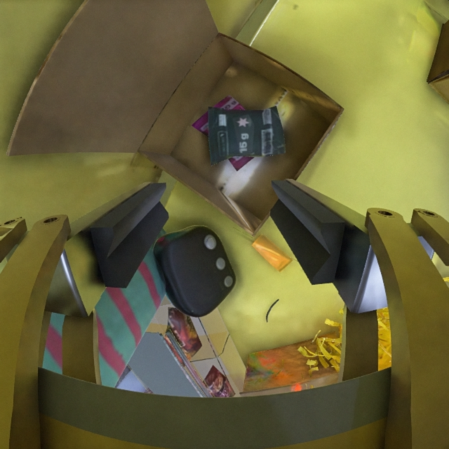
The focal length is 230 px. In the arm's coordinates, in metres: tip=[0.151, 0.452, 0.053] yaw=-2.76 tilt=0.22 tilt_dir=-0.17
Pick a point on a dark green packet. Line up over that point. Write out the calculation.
Dark green packet: pixel (224, 139)
Going straight down, the gripper lands at: (235, 186)
Offset right in the picture ≈ -0.007 m
Offset up in the picture ≈ 0.039 m
Picture right, in the arm's axes = (cos(yaw), sin(yaw)) = (cos(-2.76), sin(-2.76)) = (-0.928, -0.372)
Picture up, in the arm's axes = (-sin(yaw), cos(yaw)) = (0.372, -0.928)
Move = offset right · picture right + offset up · picture up = -0.007 · (-0.928, -0.372) + 0.039 · (0.372, -0.928) = (0.021, -0.034) m
New position = tip + move = (0.151, 0.452) + (0.021, -0.034) = (0.172, 0.418) m
Length of the move = √(0.021² + (-0.034)²) = 0.040 m
Already lined up (within 0.02 m)? 0.040 ≥ 0.02, so no
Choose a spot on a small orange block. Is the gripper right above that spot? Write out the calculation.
Small orange block: pixel (262, 240)
Going straight down, the gripper lands at: (235, 186)
Offset right in the picture ≈ 0.024 m
Offset up in the picture ≈ -0.048 m
Picture right, in the arm's axes = (cos(yaw), sin(yaw)) = (cos(-2.76), sin(-2.76)) = (-0.928, -0.372)
Picture up, in the arm's axes = (-sin(yaw), cos(yaw)) = (0.372, -0.928)
Move = offset right · picture right + offset up · picture up = 0.024 · (-0.928, -0.372) + (-0.048) · (0.372, -0.928) = (-0.040, 0.036) m
New position = tip + move = (0.151, 0.452) + (-0.040, 0.036) = (0.111, 0.488) m
Length of the move = √((-0.040)² + 0.036²) = 0.054 m
Lined up (within 0.02 m)? 0.054 ≥ 0.02, so no
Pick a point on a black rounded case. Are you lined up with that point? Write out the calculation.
Black rounded case: pixel (185, 272)
Going straight down, the gripper lands at: (235, 186)
Offset right in the picture ≈ -0.036 m
Offset up in the picture ≈ -0.064 m
Picture right, in the arm's axes = (cos(yaw), sin(yaw)) = (cos(-2.76), sin(-2.76)) = (-0.928, -0.372)
Picture up, in the arm's axes = (-sin(yaw), cos(yaw)) = (0.372, -0.928)
Move = offset right · picture right + offset up · picture up = -0.036 · (-0.928, -0.372) + (-0.064) · (0.372, -0.928) = (0.010, 0.073) m
New position = tip + move = (0.151, 0.452) + (0.010, 0.073) = (0.161, 0.525) m
Length of the move = √(0.010² + 0.073²) = 0.074 m
Lined up (within 0.02 m)? 0.074 ≥ 0.02, so no
